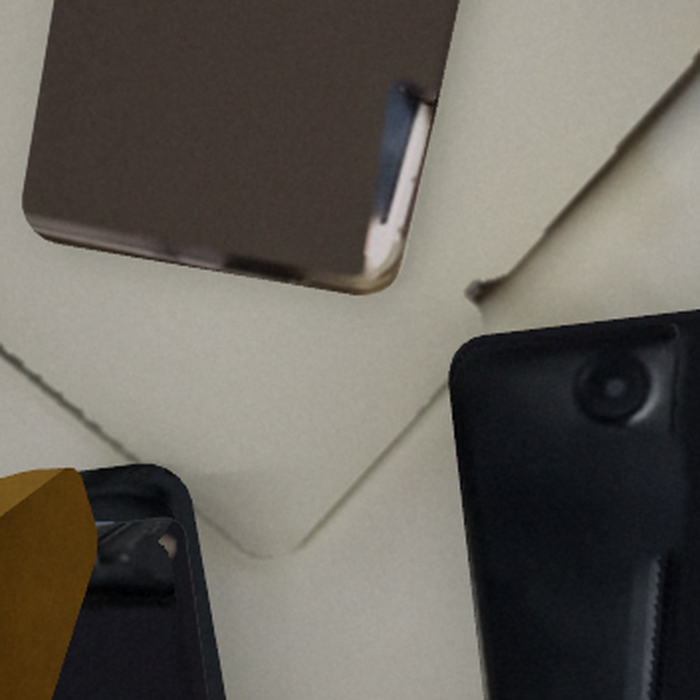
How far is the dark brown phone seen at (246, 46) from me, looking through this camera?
Roughly 13.1 cm.
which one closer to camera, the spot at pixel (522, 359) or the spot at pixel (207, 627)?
The nearer one is the spot at pixel (522, 359).
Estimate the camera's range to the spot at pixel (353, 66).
It's about 12.8 cm away.
